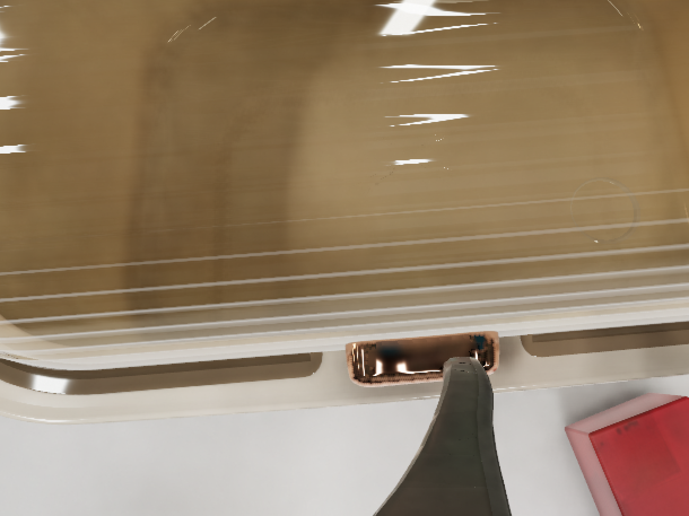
Query: How far does the hand have to reach forward to get level with the surface at column 70, row 513? (Unit: cm) Digits only.
Result: 13.5
Query: How far forward along the approach axis does the surface at column 113, row 471 sit relative to the gripper's fingertips? (Unit: cm) Digits only.
Result: 14.5
Query: Quick one: is the surface at column 70, row 513 leftward of the tool tip? Reply YES or NO.
Result: YES
Query: To point my fingers straight at the surface at column 113, row 471, up or down in my image?
Result: down
Query: How much do I need to move up or down, in my own frame, to center the gripper on the surface at column 70, row 513? (Unit: cm) Digits only. Positive means down.
Result: 16.0
Query: How far left/right must the TCP travel to sit in line with the surface at column 113, row 471? (Unit: cm) Digits only. Count right as positive.
Result: -19.6
